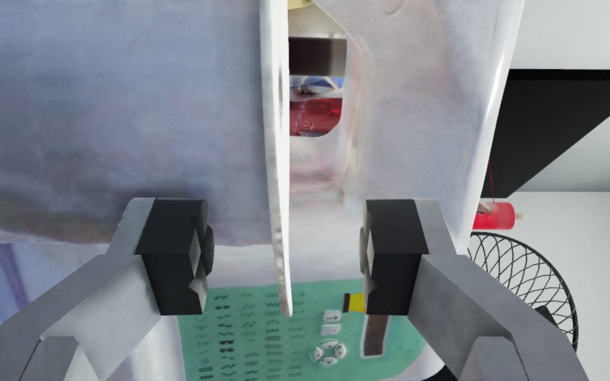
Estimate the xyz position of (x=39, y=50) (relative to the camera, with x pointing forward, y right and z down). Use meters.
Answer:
(0.094, -0.053, -0.028)

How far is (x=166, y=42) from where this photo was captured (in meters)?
0.095

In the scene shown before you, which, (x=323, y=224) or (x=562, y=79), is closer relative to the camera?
(x=323, y=224)

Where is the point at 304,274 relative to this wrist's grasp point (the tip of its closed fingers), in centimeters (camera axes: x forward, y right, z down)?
(18.8, 0.4, 4.6)

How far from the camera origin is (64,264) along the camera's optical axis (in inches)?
9.67

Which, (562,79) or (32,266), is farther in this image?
(562,79)

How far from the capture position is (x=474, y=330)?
74mm

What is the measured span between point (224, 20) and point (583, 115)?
5.875 feet

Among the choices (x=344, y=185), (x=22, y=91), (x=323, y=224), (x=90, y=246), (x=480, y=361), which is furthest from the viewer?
(x=344, y=185)

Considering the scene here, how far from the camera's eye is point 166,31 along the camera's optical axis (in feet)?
0.311

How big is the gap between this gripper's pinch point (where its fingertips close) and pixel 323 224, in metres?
0.197

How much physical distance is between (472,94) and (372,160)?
7.6cm

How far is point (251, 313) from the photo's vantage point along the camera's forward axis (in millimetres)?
297

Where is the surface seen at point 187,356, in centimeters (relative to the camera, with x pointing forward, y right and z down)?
(30.6, -7.7, 10.9)

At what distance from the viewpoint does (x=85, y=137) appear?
3.83 inches

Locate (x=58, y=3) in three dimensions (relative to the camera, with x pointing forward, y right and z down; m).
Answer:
(0.096, -0.051, -0.038)

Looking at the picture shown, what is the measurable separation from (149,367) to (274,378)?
0.086 metres

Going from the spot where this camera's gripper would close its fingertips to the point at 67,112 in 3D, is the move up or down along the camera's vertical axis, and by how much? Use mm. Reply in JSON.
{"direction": "up", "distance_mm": 22}

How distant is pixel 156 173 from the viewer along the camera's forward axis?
10.1 centimetres

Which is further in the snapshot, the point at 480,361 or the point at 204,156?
the point at 204,156

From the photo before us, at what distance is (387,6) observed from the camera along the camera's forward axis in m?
0.236

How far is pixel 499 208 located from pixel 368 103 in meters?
0.206

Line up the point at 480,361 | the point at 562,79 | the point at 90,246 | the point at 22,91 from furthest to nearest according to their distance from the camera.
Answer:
the point at 562,79 → the point at 90,246 → the point at 22,91 → the point at 480,361

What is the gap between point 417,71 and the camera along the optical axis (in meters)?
0.257

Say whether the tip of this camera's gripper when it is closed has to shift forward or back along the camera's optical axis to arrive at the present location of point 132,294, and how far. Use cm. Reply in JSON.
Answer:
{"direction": "back", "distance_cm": 1.9}

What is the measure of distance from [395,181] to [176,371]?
7.57 inches

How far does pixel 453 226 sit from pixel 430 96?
0.086 m
